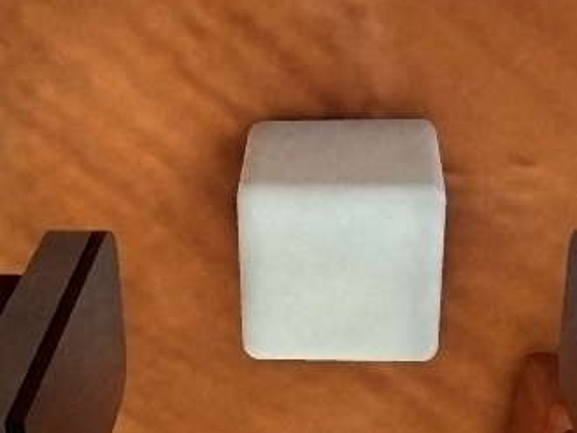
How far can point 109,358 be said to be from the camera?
4.91 inches

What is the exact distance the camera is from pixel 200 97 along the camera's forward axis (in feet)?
0.490

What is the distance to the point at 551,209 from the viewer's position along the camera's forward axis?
0.505 ft

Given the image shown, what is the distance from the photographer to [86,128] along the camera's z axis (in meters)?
0.153

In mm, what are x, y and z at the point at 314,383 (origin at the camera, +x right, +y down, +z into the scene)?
(4, 25, 170)

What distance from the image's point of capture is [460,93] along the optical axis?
0.147 meters

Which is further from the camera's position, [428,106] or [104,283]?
[428,106]

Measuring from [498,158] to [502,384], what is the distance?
3.8 centimetres

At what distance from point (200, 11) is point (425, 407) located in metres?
0.070

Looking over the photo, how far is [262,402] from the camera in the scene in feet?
0.565

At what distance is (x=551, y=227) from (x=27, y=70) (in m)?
0.075

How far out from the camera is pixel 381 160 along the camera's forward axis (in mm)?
136

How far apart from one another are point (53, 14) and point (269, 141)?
1.29 inches

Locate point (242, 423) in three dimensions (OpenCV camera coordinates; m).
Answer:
(-0.007, 0.032, 0.174)

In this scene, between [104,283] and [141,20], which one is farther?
[141,20]

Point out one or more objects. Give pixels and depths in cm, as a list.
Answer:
- light blue cube (363, 195): 13.0 cm

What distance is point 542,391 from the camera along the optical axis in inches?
6.26
